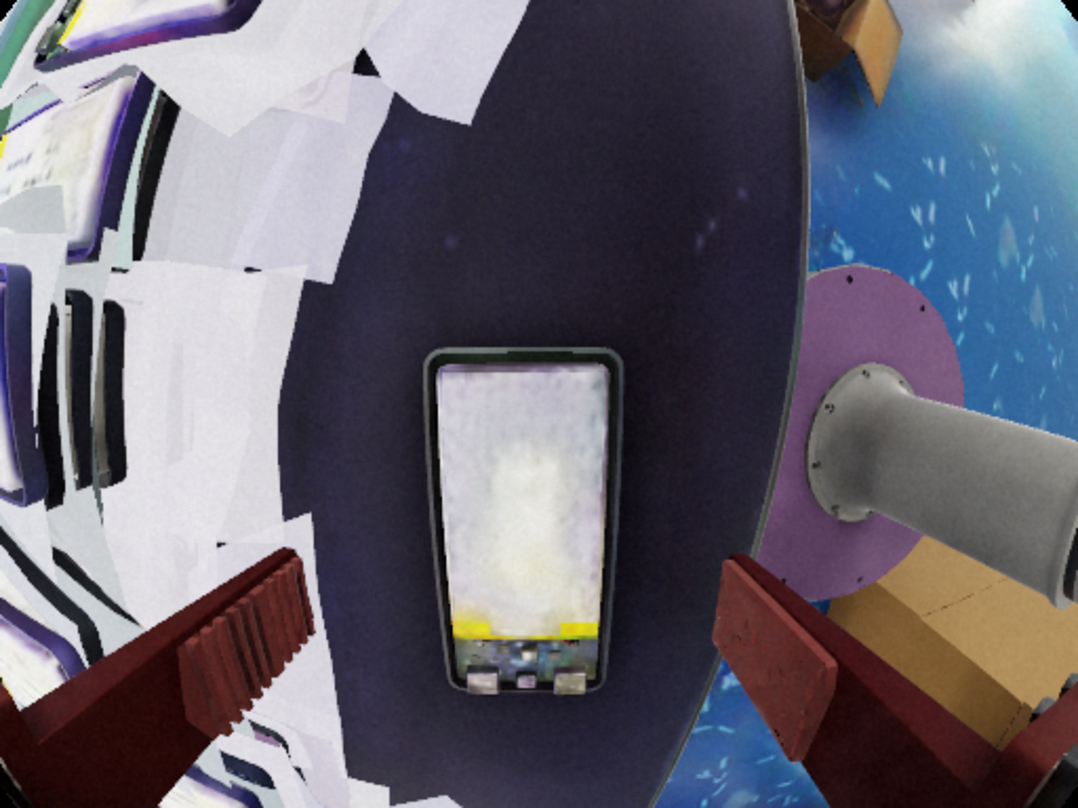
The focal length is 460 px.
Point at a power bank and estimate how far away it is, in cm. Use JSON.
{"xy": [531, 409], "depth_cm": 14.3}
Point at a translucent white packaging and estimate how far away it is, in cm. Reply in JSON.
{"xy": [51, 247], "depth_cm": 6.1}
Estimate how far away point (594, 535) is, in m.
0.149
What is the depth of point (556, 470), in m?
0.145
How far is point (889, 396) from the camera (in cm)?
50.3
